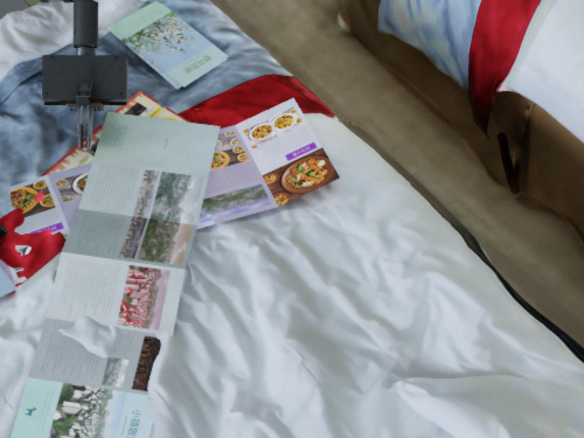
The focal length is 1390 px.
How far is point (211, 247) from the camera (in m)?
2.476
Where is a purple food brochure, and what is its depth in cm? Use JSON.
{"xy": [277, 172], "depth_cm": 257.8}
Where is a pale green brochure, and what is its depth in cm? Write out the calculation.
Position in the image: (150, 213)
Opposite edges: (57, 271), (179, 299)
Apparent size = √((179 − 57)² + (299 − 271)²) = 125 px
Real size ≈ 22.0 cm
Distance = focal length × real size ÷ apparent size = 1390 × 22.0 ÷ 125 = 244.6 cm
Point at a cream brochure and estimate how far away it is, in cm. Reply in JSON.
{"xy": [143, 99], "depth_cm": 269.8}
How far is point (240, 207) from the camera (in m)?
2.531
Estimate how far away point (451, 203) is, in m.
3.238
